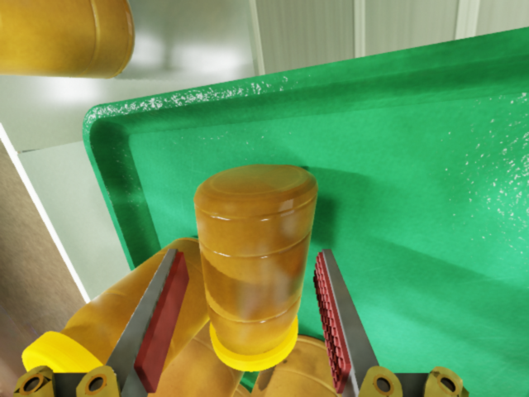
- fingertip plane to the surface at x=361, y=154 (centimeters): 2
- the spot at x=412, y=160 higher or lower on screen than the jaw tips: higher
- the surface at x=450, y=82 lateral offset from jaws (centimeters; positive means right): +8
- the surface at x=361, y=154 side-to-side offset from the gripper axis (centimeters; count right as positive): +6
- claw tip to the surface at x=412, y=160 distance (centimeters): 10
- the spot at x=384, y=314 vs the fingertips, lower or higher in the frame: lower
